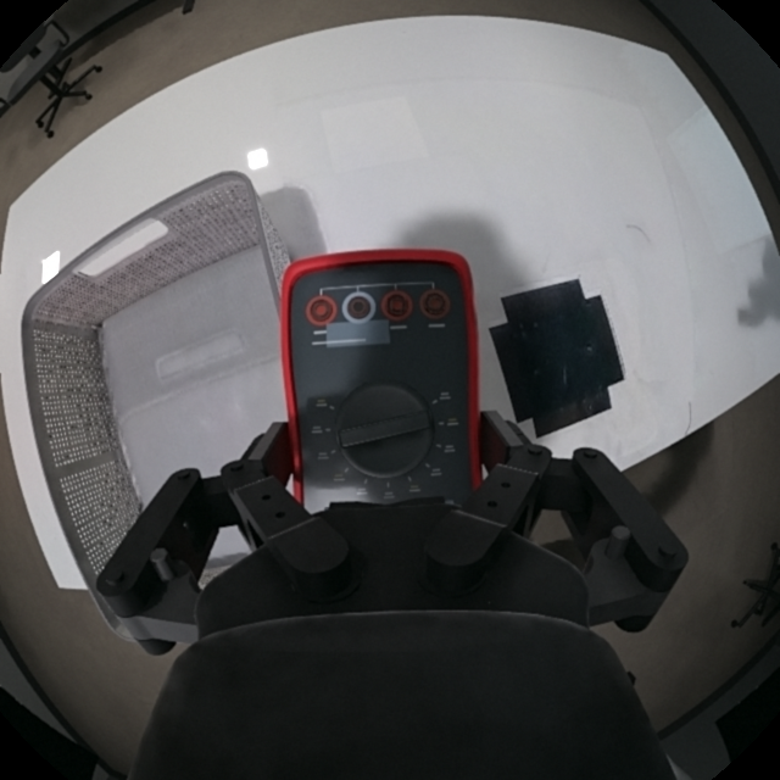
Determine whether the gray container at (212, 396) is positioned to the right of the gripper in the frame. Nope
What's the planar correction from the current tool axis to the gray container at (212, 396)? Left by 18.3 centimeters and down by 4.5 centimeters
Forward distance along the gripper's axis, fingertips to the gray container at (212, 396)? 18.2 centimeters
